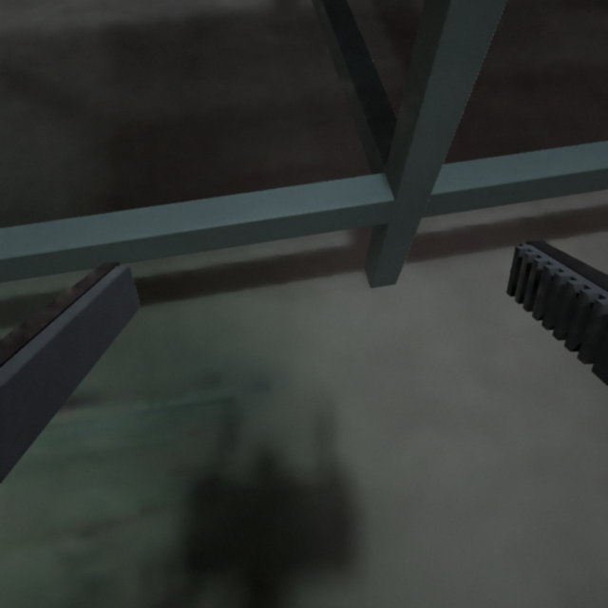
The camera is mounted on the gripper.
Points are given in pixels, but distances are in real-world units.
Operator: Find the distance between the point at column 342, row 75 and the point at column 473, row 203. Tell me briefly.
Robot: About 0.263m apart.
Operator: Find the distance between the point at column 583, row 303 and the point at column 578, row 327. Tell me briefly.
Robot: About 0.005m apart.
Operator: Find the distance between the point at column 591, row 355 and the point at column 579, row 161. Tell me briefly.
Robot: About 0.475m apart.
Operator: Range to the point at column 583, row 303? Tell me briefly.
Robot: The point at column 583, row 303 sits about 0.070m away.
